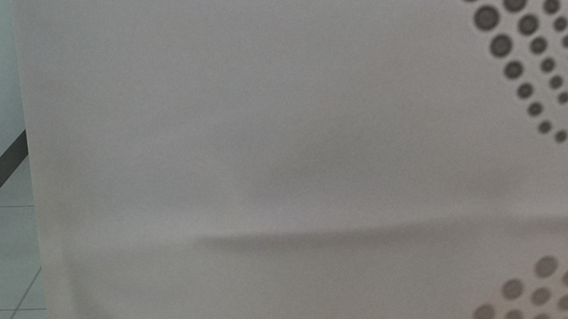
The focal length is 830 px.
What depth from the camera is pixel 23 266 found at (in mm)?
2248

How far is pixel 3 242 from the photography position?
2.386 metres

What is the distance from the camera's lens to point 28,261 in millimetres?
2273

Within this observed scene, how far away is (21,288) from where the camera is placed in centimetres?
213.9

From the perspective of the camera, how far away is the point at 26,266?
2248 millimetres
